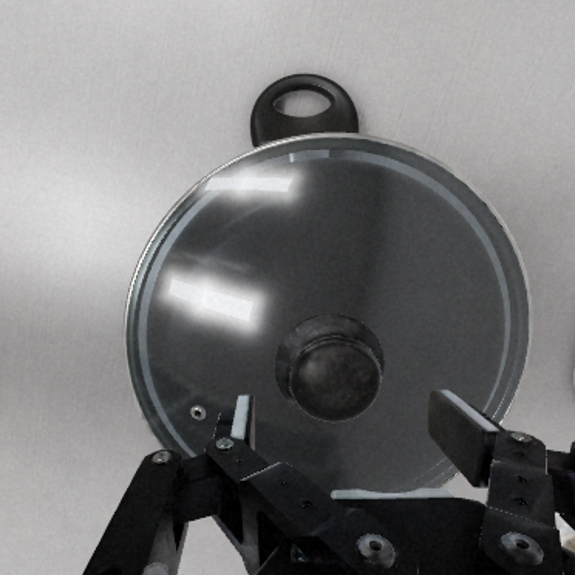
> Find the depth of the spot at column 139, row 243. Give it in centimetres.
30.7 centimetres
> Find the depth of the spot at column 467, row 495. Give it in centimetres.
35.8 centimetres
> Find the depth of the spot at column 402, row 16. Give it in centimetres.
30.0 centimetres
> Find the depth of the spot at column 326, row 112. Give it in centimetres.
28.8 centimetres
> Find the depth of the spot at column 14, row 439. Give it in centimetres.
32.1 centimetres
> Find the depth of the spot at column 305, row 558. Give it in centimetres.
6.7 centimetres
